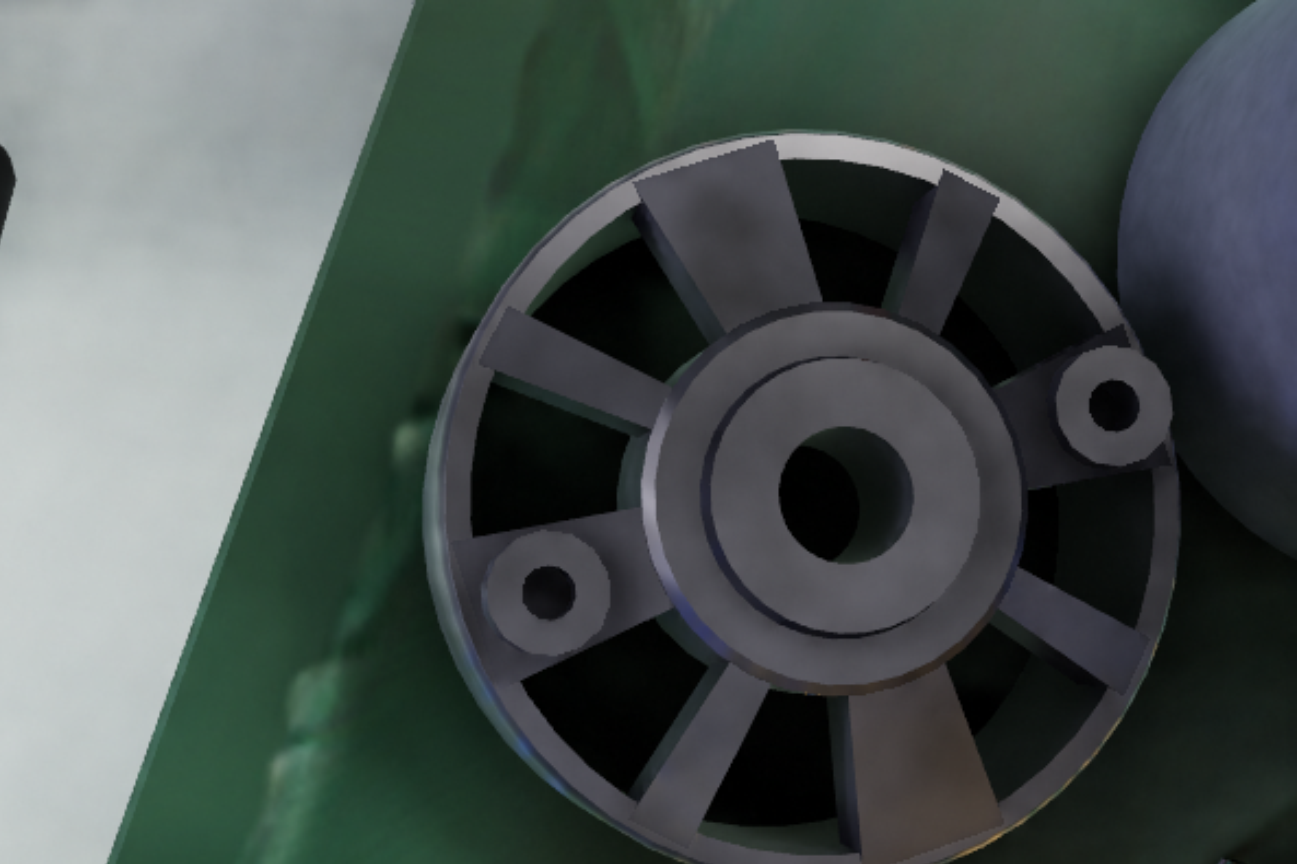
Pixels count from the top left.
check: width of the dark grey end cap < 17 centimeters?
Yes.
